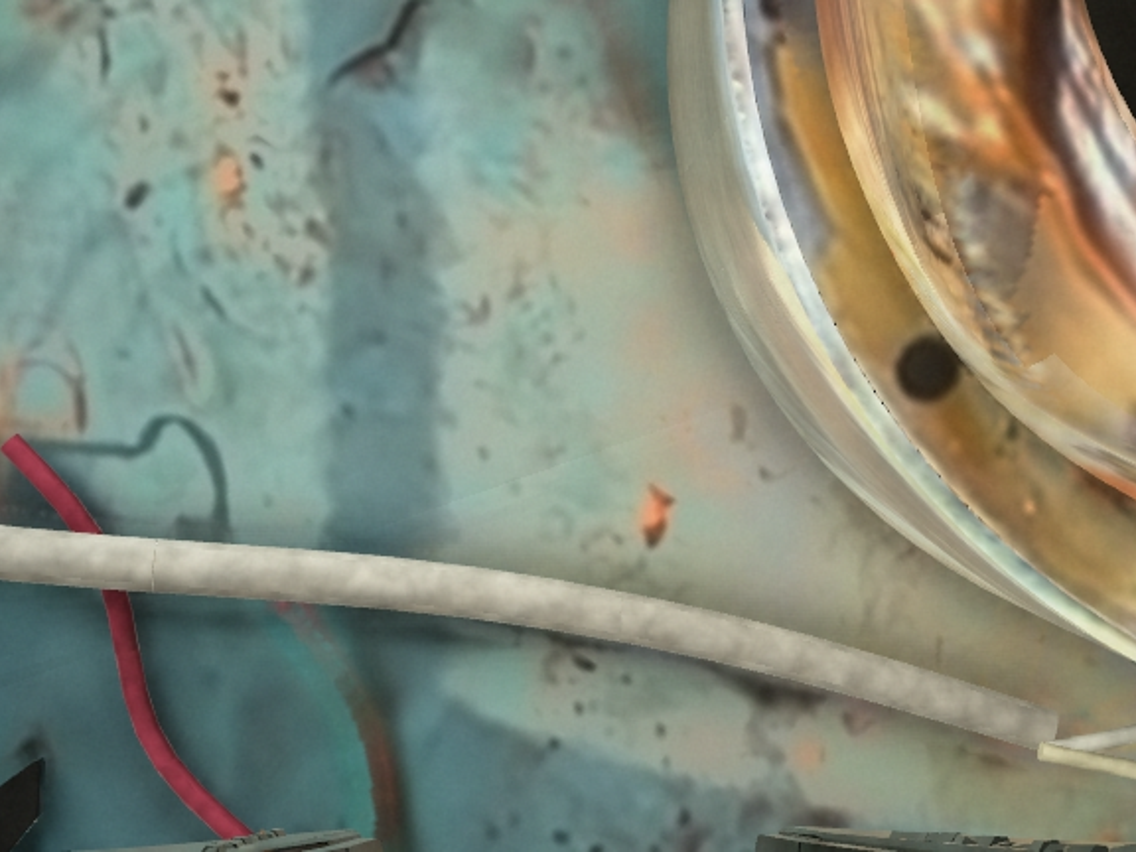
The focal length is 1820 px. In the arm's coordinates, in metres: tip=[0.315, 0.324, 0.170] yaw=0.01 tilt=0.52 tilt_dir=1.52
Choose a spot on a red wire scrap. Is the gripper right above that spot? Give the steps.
Red wire scrap: pixel (141, 720)
Where the gripper would land: (538, 647)
Error right in the picture ≈ -0.038 m
Error up in the picture ≈ -0.007 m
Picture right, in the arm's axes = (cos(yaw), sin(yaw)) = (cos(0.01), sin(0.01)) = (1.000, 0.010)
Picture up, in the arm's axes = (-sin(yaw), cos(yaw)) = (-0.010, 1.000)
Move = error right × picture right + error up × picture up = -0.038 × (1.000, 0.010) + (-0.007) × (-0.010, 1.000) = (-0.038, -0.007) m
New position = tip + move = (0.315, 0.324) + (-0.038, -0.007) = (0.277, 0.317) m
Length of the move = √((-0.038)² + (-0.007)²) = 0.039 m
Lined up (within 0.02 m)? 0.039 ≥ 0.02, so no
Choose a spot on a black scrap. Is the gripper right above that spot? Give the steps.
Black scrap: pixel (16, 815)
Where the gripper would land: (538, 647)
Error right in the picture ≈ -0.050 m
Error up in the picture ≈ -0.015 m
Picture right, in the arm's axes = (cos(yaw), sin(yaw)) = (cos(0.01), sin(0.01)) = (1.000, 0.010)
Picture up, in the arm's axes = (-sin(yaw), cos(yaw)) = (-0.010, 1.000)
Move = error right × picture right + error up × picture up = -0.050 × (1.000, 0.010) + (-0.015) × (-0.010, 1.000) = (-0.050, -0.015) m
New position = tip + move = (0.315, 0.324) + (-0.050, -0.015) = (0.265, 0.309) m
Length of the move = √((-0.050)² + (-0.015)²) = 0.052 m
Lined up (within 0.02 m)? 0.052 ≥ 0.02, so no
